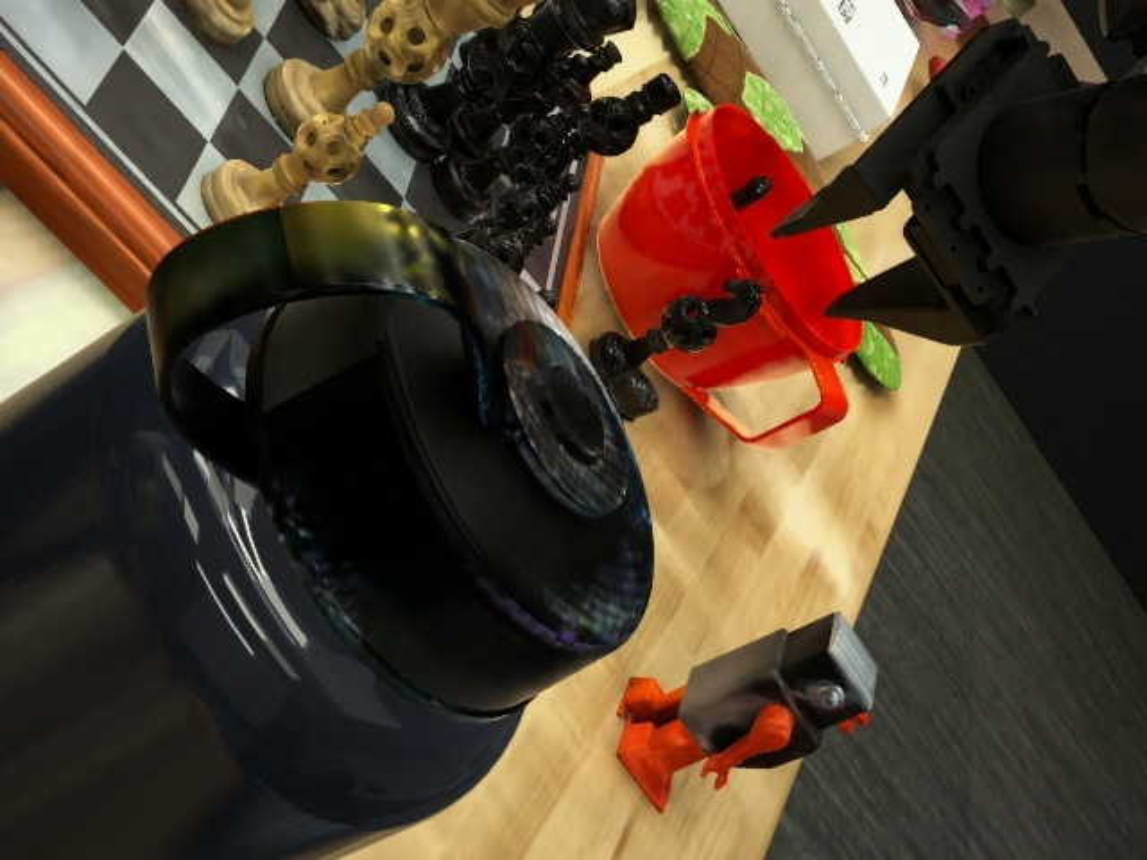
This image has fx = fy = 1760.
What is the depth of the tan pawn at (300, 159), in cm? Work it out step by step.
Physical size ≈ 6.2 cm
Opposite edges: (201, 196), (379, 130)
Size in pixels = √((379 - 201)² + (196 - 130)²) = 190 px
Distance = focal length × physical size / size in pixels = 1760 × 6.2 / 190 = 57.4 cm
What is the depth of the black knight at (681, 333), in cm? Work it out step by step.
Physical size ≈ 2.4 cm
Opposite edges: (667, 304), (690, 352)
Size in pixels = √((690 - 667)² + (352 - 304)²) = 53 px
Distance = focal length × physical size / size in pixels = 1760 × 2.4 / 53 = 79.7 cm
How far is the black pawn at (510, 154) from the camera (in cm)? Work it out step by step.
Physical size ≈ 7.0 cm
Opposite edges: (441, 200), (586, 104)
Size in pixels = √((586 - 441)² + (200 - 104)²) = 174 px
Distance = focal length × physical size / size in pixels = 1760 × 7.0 / 174 = 70.8 cm
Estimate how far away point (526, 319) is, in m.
0.254
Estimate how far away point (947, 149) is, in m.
0.668
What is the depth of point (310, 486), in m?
0.231
